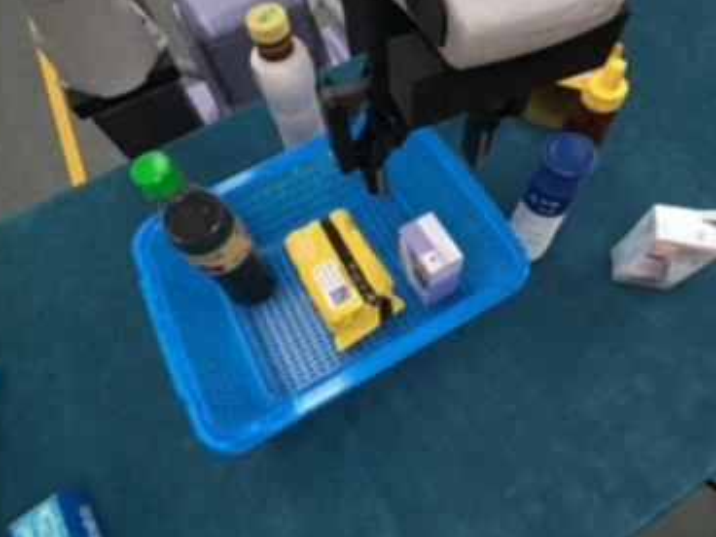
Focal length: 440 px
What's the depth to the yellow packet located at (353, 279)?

Looking through the camera, the yellow packet located at (353, 279) is about 482 mm away.

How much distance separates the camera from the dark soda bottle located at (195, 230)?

In this image, the depth of the dark soda bottle located at (195, 230) is roughly 375 mm.

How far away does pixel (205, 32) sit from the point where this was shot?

Along the camera's viewing axis, pixel (205, 32) is 731 mm out.

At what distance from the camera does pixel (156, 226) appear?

The camera's distance to pixel (156, 226) comes out to 481 mm.

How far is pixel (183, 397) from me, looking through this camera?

In this image, the depth of pixel (183, 397) is roughly 401 mm.

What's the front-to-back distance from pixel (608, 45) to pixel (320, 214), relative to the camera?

The distance from the camera to pixel (320, 214) exceeds that to pixel (608, 45) by 401 mm.

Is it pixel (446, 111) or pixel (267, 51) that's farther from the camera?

Checking pixel (446, 111) against pixel (267, 51), the farther from the camera turns out to be pixel (267, 51).

